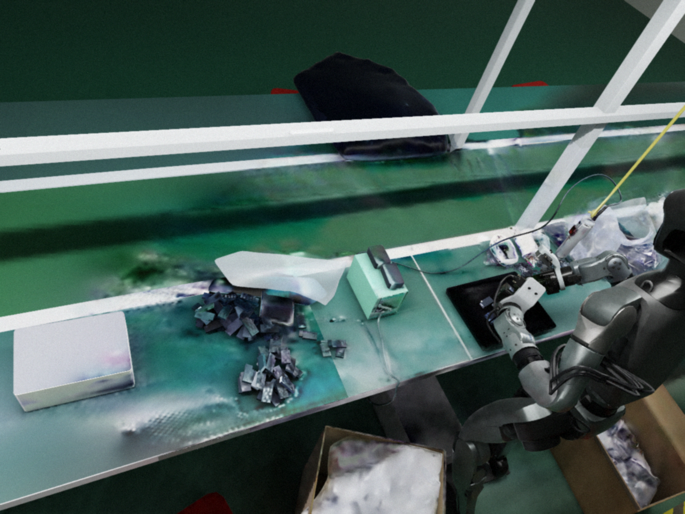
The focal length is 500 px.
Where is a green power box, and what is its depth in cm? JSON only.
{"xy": [370, 300], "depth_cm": 117.6}
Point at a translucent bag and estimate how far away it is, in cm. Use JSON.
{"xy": [310, 286], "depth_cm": 115.0}
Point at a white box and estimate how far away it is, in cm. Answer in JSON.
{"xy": [50, 354], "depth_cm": 91.4}
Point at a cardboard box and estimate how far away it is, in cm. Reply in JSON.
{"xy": [311, 470], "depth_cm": 141.8}
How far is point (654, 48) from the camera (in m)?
1.115
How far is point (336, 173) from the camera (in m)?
1.549
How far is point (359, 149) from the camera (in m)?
1.586
